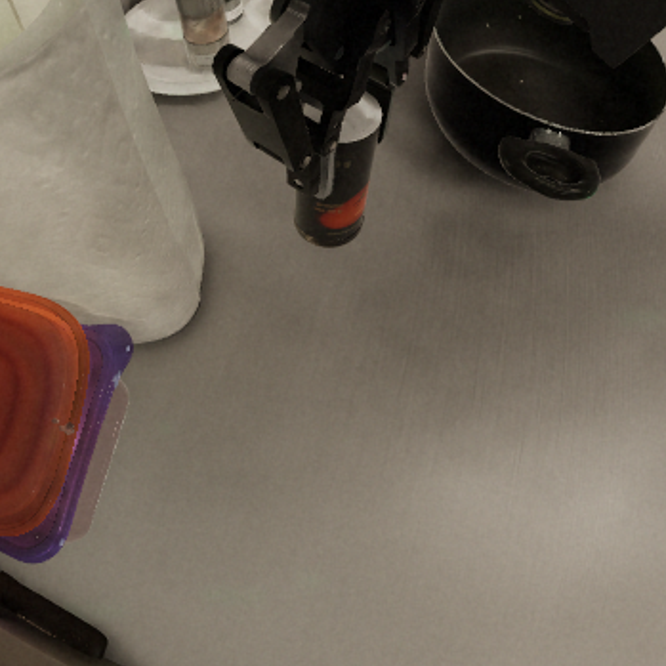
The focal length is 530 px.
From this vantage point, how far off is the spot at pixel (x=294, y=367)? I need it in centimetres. 39.8 cm.
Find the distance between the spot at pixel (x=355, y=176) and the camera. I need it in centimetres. 24.7 cm.
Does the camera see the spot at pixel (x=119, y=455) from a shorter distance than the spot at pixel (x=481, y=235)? Yes.
